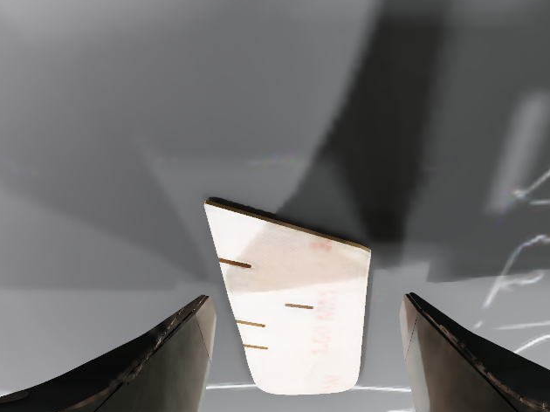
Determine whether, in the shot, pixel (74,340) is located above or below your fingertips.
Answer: below
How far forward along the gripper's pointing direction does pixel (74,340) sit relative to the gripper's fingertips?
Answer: approximately 0.8 cm
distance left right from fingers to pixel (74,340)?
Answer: left: 8.1 cm
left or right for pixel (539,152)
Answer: right
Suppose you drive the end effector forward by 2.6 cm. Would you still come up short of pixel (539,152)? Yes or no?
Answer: no
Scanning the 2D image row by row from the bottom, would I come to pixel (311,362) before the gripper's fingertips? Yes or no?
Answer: yes
